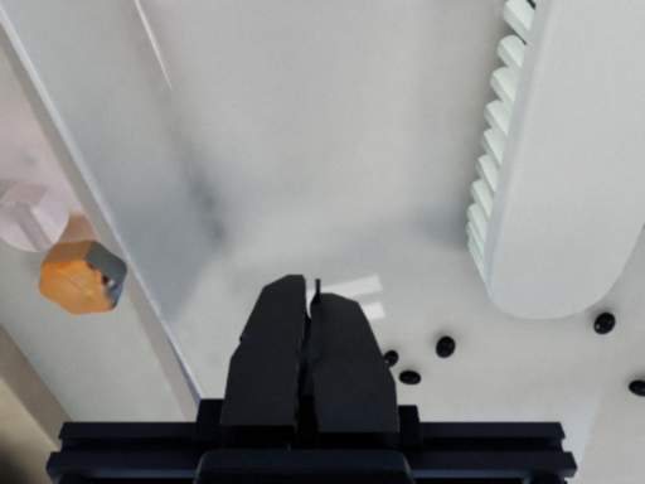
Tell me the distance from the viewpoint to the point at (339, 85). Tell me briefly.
5.5 inches, roughly.
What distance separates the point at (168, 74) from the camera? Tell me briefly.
About 5.4 inches from the camera.
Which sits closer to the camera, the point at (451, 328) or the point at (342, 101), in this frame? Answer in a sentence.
I'd say the point at (342, 101).
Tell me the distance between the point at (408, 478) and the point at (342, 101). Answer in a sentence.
My estimate is 3.9 inches.
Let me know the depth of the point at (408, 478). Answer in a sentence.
Its depth is about 2.7 inches.
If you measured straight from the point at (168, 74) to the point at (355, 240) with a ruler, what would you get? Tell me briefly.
Estimated: 2.8 inches.
